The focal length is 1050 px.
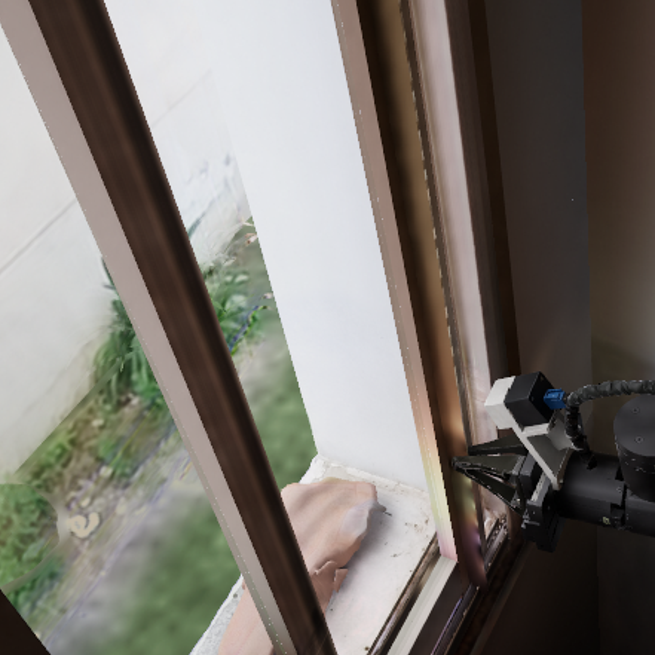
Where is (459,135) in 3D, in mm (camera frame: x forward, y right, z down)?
(764, 97, -140)

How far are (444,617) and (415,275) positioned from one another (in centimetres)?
40.5

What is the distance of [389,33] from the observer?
61.8 cm

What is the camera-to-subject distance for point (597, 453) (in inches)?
32.85

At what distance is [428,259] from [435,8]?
0.564 feet

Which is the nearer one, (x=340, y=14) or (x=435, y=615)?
(x=340, y=14)

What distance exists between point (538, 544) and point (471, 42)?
39.8 cm

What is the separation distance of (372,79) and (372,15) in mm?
39

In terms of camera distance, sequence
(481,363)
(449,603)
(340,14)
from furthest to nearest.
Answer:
(449,603)
(481,363)
(340,14)

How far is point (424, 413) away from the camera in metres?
0.857

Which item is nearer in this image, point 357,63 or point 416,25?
point 357,63

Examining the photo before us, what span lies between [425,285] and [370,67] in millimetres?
190

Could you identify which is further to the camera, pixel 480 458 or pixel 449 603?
pixel 449 603

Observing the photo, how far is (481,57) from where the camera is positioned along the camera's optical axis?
722mm

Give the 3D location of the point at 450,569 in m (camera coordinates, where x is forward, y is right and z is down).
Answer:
(0.999, 0.117, 0.229)

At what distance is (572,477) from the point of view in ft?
2.700

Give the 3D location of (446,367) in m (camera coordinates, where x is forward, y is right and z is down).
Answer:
(0.820, 0.093, 0.031)

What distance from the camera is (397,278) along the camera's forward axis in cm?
75.3

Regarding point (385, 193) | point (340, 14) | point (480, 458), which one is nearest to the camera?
point (340, 14)

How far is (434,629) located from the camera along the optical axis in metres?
0.994

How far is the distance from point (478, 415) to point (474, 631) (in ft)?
0.723

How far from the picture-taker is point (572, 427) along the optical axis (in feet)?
2.566

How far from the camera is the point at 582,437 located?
79.9cm
